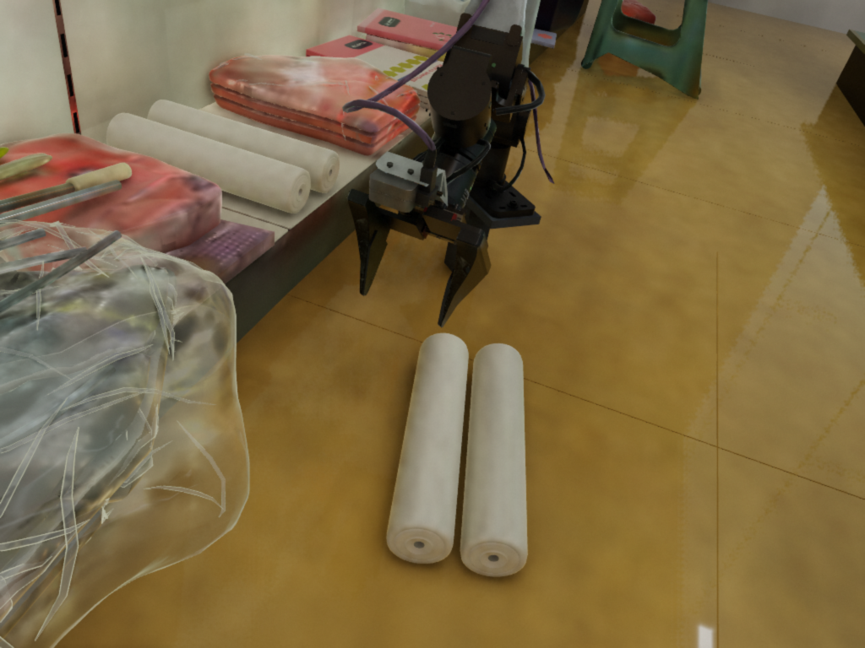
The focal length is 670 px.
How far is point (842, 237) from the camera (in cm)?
141.7
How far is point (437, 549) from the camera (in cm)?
60.6
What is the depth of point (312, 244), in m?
0.96
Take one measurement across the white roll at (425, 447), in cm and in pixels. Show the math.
Physical size ~ 6.1 cm
Edges: (402, 445), (461, 450)
Size in the image = sqrt((461 - 402)**2 + (450 - 445)**2) = 59 px
